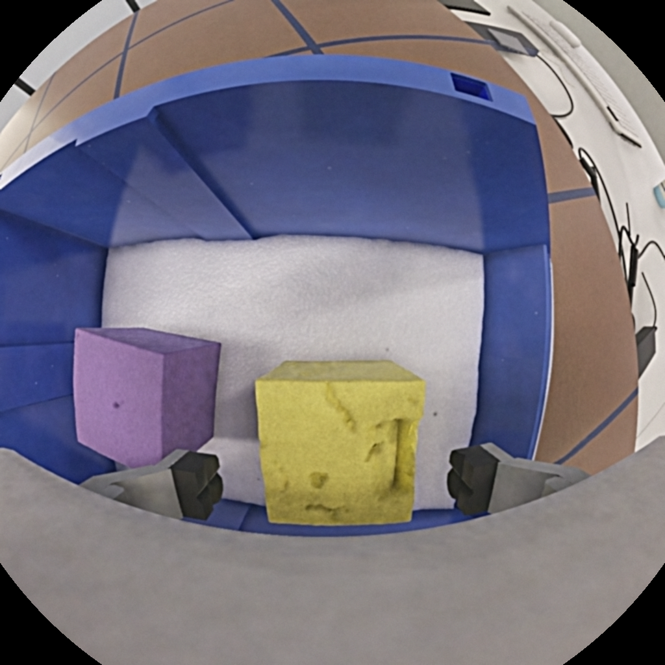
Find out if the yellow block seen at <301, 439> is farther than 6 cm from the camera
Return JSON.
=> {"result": true}
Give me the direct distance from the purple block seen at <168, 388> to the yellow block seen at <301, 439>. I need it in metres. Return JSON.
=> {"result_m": 0.057}
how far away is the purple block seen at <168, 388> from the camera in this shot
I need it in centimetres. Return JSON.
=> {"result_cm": 9.8}
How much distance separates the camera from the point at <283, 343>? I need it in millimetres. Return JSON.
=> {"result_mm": 151}
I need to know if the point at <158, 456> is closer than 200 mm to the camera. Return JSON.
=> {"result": true}
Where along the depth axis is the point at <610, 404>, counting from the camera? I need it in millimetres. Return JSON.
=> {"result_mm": 185}
